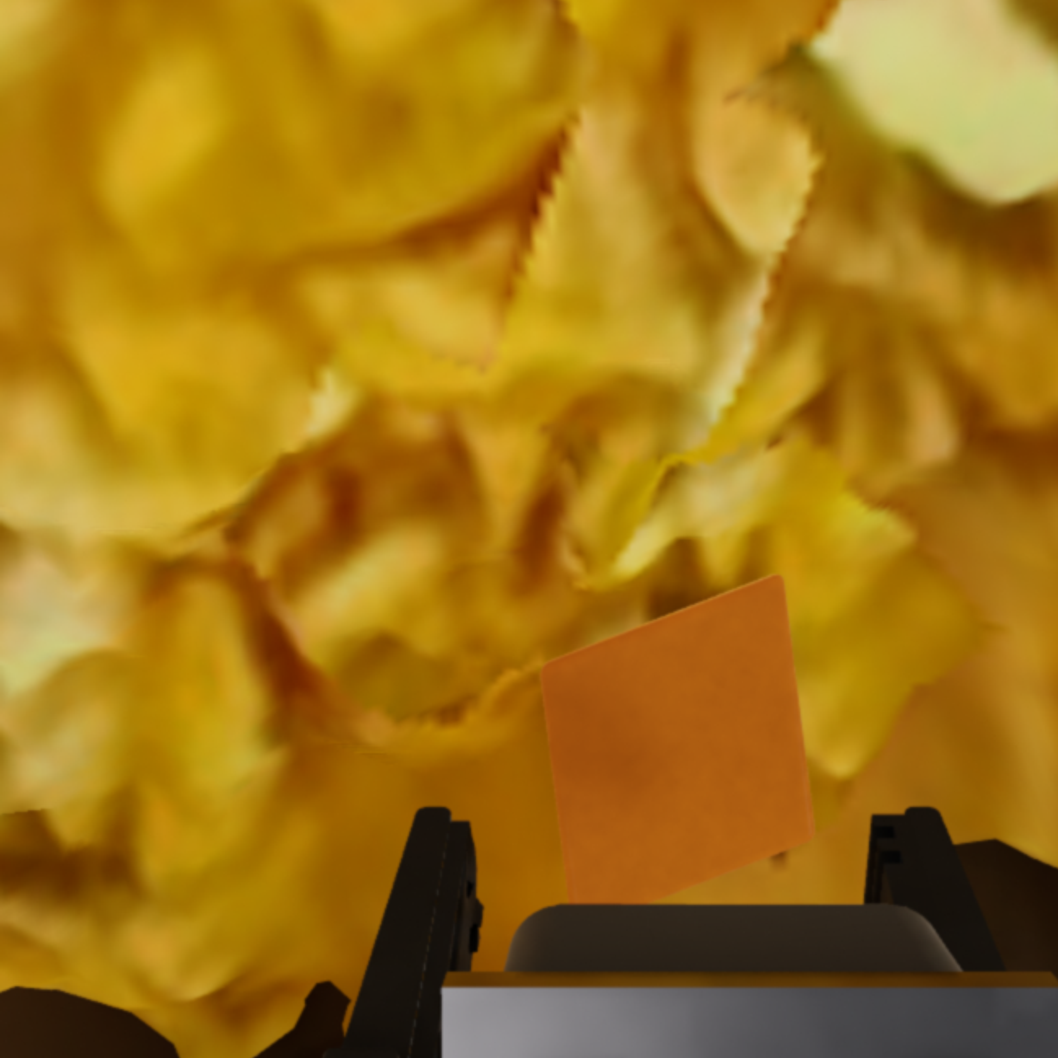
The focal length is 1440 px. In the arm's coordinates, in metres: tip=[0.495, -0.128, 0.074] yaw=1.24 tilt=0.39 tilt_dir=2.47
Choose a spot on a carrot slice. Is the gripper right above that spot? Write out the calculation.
Carrot slice: at (634, 744)
Where the gripper would land: (642, 805)
Offset right in the picture ≈ 0.000 m
Offset up in the picture ≈ 0.007 m
Picture right, in the arm's axes = (cos(yaw), sin(yaw)) = (cos(1.24), sin(1.24)) = (0.325, 0.946)
Picture up, in the arm's axes = (-sin(yaw), cos(yaw)) = (-0.946, 0.325)
Move = offset right * picture right + offset up * picture up = 0.000 * (0.325, 0.946) + 0.007 * (-0.946, 0.325) = (-0.007, 0.002) m
Goal = tip + move = (0.495, -0.128) + (-0.007, 0.002) = (0.488, -0.126) m
Length of the move = sqrt((-0.007)^2 + 0.002^2) = 0.007 m
Lined up (within 0.02 m)? 0.007 < 0.02, so yes
